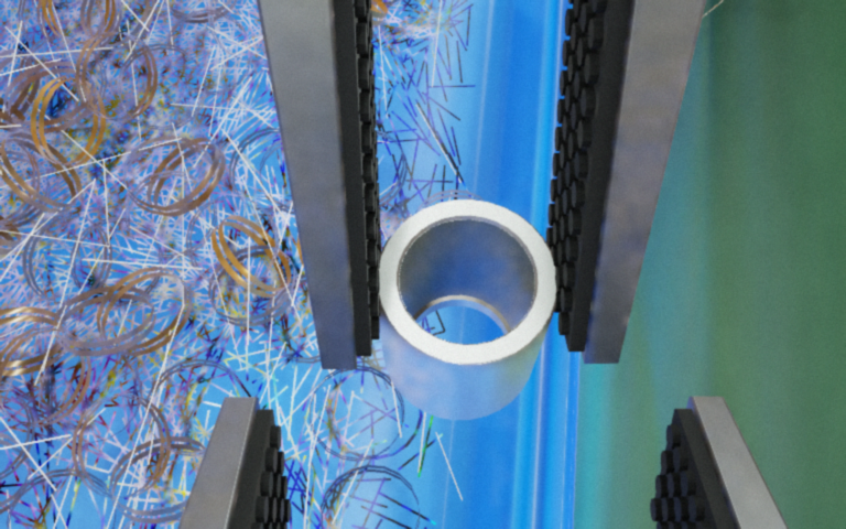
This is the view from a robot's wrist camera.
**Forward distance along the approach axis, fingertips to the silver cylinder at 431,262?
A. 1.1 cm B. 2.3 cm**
B. 2.3 cm

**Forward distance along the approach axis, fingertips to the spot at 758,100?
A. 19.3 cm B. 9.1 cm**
A. 19.3 cm

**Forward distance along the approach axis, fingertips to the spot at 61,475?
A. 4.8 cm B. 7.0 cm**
B. 7.0 cm

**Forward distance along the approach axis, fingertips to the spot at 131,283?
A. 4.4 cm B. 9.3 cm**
B. 9.3 cm

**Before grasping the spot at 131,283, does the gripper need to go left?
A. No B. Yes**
B. Yes

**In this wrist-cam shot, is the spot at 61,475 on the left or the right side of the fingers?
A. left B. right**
A. left

